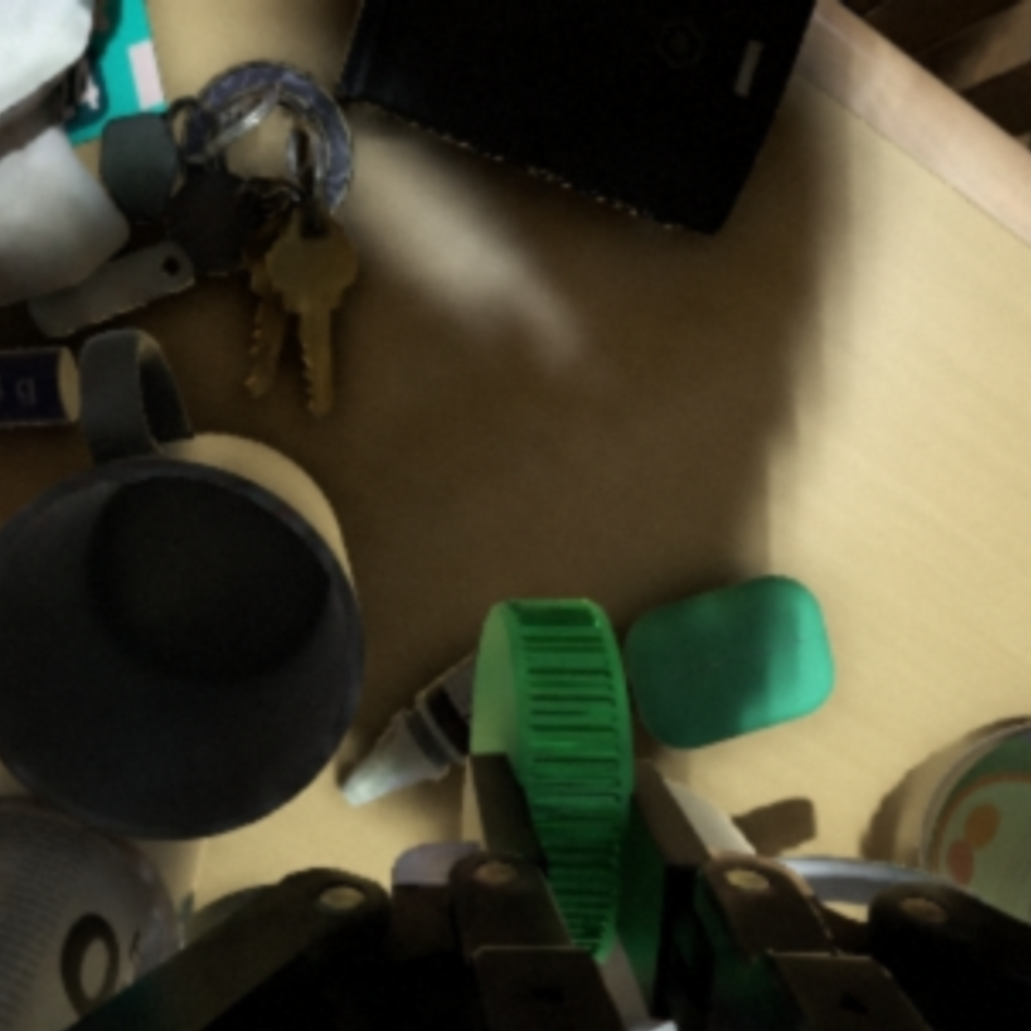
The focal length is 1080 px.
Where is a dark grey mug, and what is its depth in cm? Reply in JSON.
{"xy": [188, 651], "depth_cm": 32.4}
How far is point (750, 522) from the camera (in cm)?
32.9
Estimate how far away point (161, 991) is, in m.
0.100
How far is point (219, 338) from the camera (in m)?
0.309
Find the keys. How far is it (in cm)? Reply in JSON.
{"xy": [199, 216], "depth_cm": 29.2}
